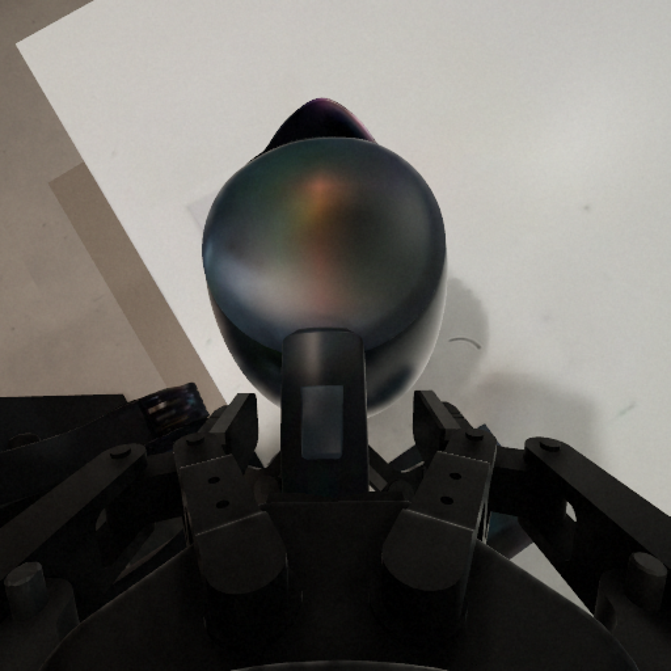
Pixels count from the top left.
checking depth order, point (x=469, y=39) or the kettle at (x=292, y=240) nearer the camera?
The kettle at (x=292, y=240).

depth from camera for point (x=68, y=29)
19.4 inches.

Which is farther from the spot the photo was taken from, point (x=152, y=71) or point (x=233, y=277)?
Point (x=152, y=71).

